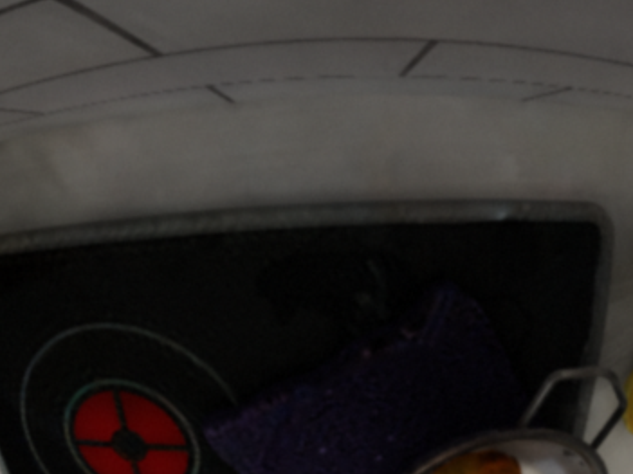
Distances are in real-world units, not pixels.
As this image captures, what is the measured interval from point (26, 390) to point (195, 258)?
3.91 inches

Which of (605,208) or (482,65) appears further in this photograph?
(605,208)

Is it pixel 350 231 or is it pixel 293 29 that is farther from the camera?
pixel 350 231

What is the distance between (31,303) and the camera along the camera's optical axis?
0.517 feet

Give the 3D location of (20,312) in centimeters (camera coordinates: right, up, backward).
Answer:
(-11.7, -2.6, -15.8)

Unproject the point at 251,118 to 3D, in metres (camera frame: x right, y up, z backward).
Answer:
(-0.021, 0.040, -0.151)

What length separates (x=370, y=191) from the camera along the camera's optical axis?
15.4cm

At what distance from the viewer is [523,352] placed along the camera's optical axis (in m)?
0.159

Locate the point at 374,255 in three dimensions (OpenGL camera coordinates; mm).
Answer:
(19, -6, -154)

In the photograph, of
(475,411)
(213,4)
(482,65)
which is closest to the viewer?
(213,4)

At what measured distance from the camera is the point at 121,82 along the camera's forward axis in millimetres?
95

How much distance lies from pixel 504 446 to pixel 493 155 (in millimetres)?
105

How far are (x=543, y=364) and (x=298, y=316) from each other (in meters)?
0.096

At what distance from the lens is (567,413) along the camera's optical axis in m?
0.163

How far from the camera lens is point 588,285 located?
0.154 metres

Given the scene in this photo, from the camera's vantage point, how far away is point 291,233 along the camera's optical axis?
15.3cm

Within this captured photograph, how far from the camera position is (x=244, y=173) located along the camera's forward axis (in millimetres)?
154

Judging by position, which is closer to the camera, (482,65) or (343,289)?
(482,65)

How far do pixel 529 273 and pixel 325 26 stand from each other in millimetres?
121

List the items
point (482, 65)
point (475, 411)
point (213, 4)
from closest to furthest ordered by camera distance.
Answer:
point (213, 4)
point (482, 65)
point (475, 411)

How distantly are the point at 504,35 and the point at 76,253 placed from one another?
150mm

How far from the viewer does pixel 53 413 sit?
0.165 metres

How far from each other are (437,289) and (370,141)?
0.053 metres
